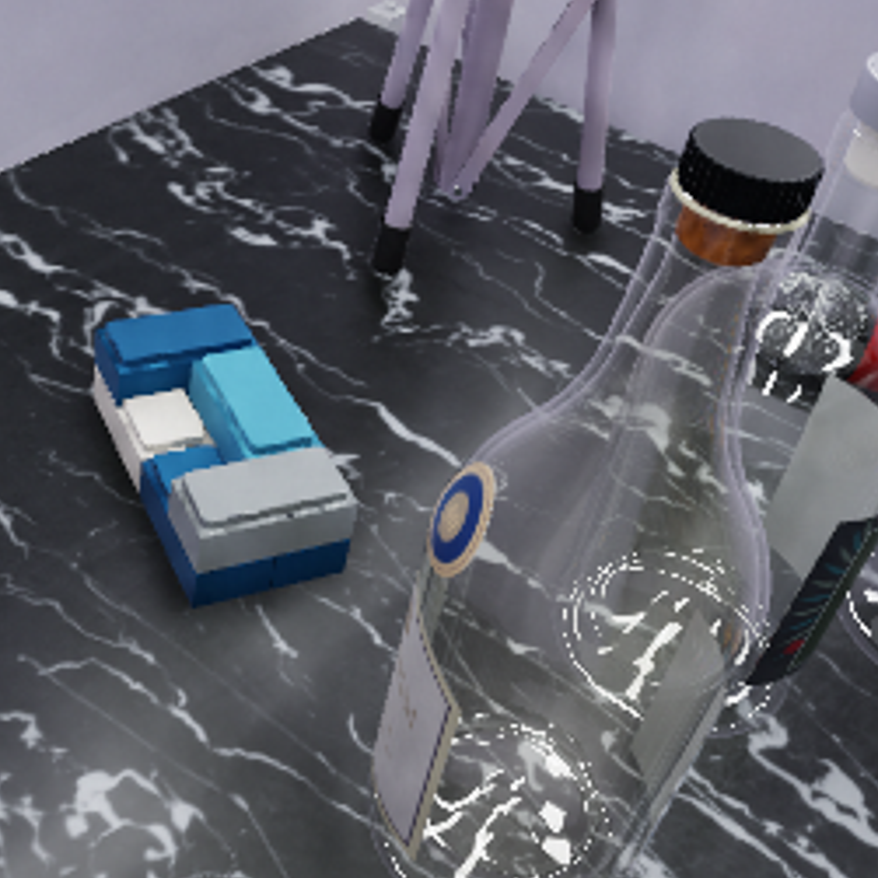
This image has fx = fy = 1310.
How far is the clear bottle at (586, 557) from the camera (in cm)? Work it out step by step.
True size ≈ 8.6 cm
Opposite edges: (434, 517), (769, 606)
Apparent size = sqrt((769 - 434)^2 + (606 - 517)^2) = 347 px
Depth = focal length * true size / apparent size = 1310 * 8.6 / 347 = 32.5 cm
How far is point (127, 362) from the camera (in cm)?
53.7
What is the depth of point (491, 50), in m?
0.668
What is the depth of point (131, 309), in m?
0.635
